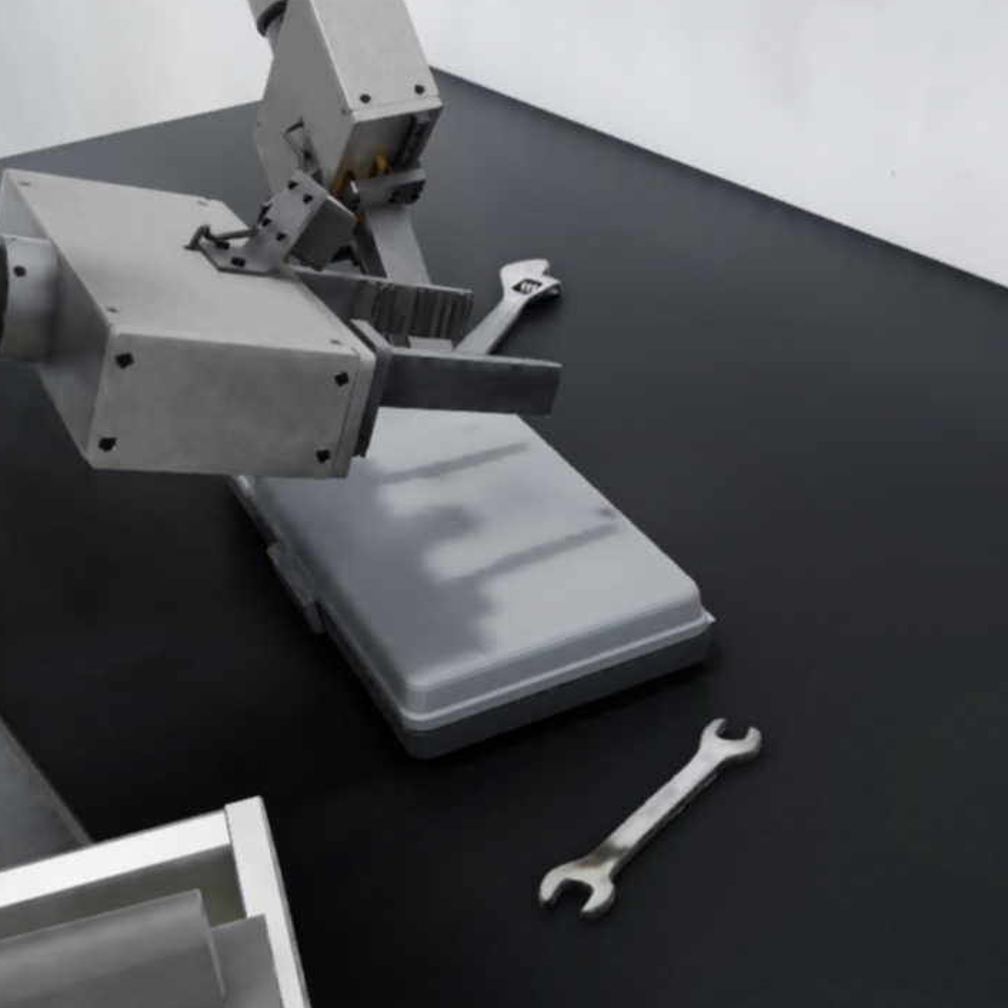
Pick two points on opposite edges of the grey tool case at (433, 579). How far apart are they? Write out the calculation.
Physical size ≈ 13.0 cm
Opposite edges: (314, 631), (610, 503)
Size in pixels = √((610 − 314)² + (631 − 503)²) = 322 px
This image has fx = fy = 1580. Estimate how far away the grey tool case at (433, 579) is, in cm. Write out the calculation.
Depth = focal length × physical size / size in pixels = 1580 × 13.0 / 322 = 63.8 cm
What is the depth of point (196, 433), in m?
0.479
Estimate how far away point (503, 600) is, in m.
0.592
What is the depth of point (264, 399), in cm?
48.5
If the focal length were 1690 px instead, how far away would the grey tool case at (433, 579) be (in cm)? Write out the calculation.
Depth = focal length × physical size / size in pixels = 1690 × 13.0 / 322 = 68.2 cm
